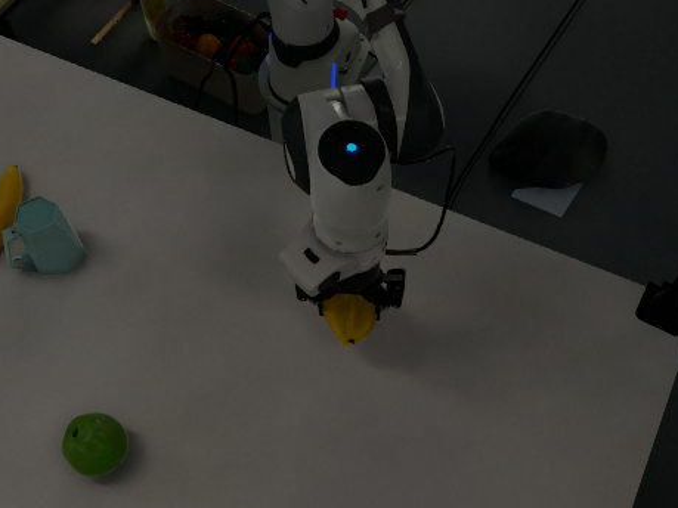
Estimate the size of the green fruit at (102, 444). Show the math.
Actual span ≈ 8.3 cm
Opposite edges: (62, 444), (128, 444)
Apparent span = 128 - 62 = 66 px
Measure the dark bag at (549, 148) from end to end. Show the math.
Actual span ≈ 28.1 cm
Opposite edges: (502, 137), (602, 162)
Apparent span = √((602 - 502)² + (162 - 137)²) = 103 px
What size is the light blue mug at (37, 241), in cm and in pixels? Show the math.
Actual span ≈ 11.8 cm
Opposite edges: (17, 206), (56, 274)
Apparent span = √((56 - 17)² + (274 - 206)²) = 78 px
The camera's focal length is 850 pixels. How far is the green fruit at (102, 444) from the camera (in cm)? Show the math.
Depth = focal length × actual span / apparent span = 850 × 8.3 / 66 = 106.9 cm
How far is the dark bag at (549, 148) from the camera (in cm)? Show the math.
Depth = focal length × actual span / apparent span = 850 × 28.1 / 103 = 231.9 cm
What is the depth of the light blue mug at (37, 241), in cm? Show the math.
Depth = focal length × actual span / apparent span = 850 × 11.8 / 78 = 128.6 cm
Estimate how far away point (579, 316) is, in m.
1.277
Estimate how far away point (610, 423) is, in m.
1.198
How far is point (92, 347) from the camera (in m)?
1.235
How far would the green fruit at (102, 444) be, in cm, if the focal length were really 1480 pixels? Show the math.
Depth = focal length × actual span / apparent span = 1480 × 8.3 / 66 = 186.1 cm
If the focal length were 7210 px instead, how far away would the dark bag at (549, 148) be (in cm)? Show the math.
Depth = focal length × actual span / apparent span = 7210 × 28.1 / 103 = 1967.0 cm
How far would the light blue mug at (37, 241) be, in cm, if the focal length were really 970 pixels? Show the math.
Depth = focal length × actual span / apparent span = 970 × 11.8 / 78 = 146.7 cm
